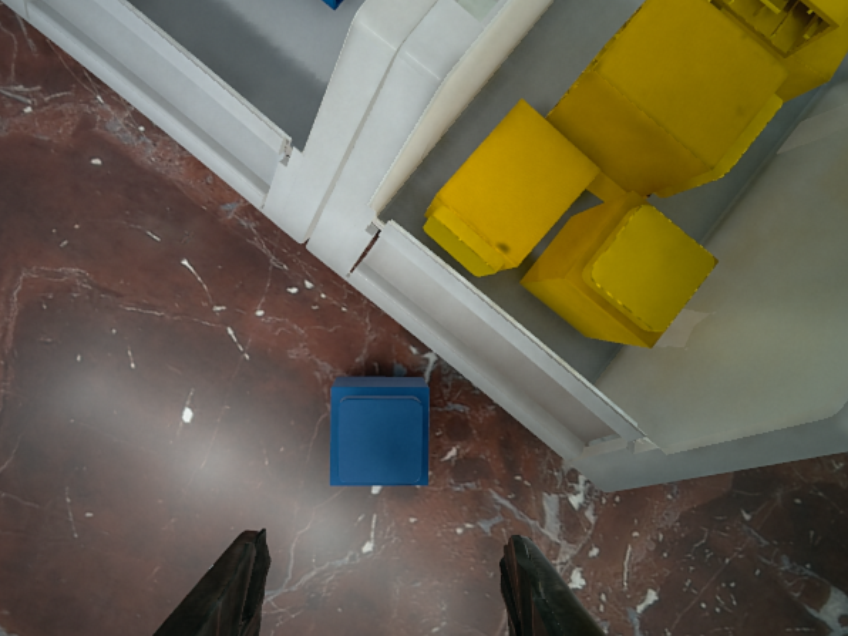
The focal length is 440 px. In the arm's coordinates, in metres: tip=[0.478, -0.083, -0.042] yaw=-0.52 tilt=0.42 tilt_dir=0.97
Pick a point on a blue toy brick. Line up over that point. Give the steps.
Blue toy brick: at (374, 450)
Spot straight below the gripper: (382, 474)
Gap right in the picture ≈ -0.002 m
Gap up in the picture ≈ 0.008 m
Picture right, in the arm's axes = (cos(yaw), sin(yaw)) = (cos(-0.52), sin(-0.52)) = (0.868, -0.497)
Picture up, in the arm's axes = (-sin(yaw), cos(yaw)) = (0.497, 0.868)
Move = gap right × picture right + gap up × picture up = -0.002 × (0.868, -0.497) + 0.008 × (0.497, 0.868) = (0.002, 0.008) m
Target = tip + move = (0.478, -0.083) + (0.002, 0.008) = (0.480, -0.075) m
Distance to move = √(0.002² + 0.008²) = 0.008 m
Lined up to begin with (within 0.02 m)? 0.008 < 0.02, so yes
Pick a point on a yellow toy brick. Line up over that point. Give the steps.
Yellow toy brick: at (491, 236)
Spot straight below the gripper: (382, 474)
Gap right in the picture ≈ 0.031 m
Gap up in the picture ≈ 0.074 m
Picture right, in the arm's axes = (cos(yaw), sin(yaw)) = (cos(-0.52), sin(-0.52)) = (0.868, -0.497)
Picture up, in the arm's axes = (-sin(yaw), cos(yaw)) = (0.497, 0.868)
Move = gap right × picture right + gap up × picture up = 0.031 × (0.868, -0.497) + 0.074 × (0.497, 0.868) = (0.064, 0.049) m
Target = tip + move = (0.478, -0.083) + (0.064, 0.049) = (0.542, -0.034) m
Distance to move = √(0.064² + 0.049²) = 0.081 m
Lined up to begin with (within 0.02 m)? 0.081 ≥ 0.02, so no
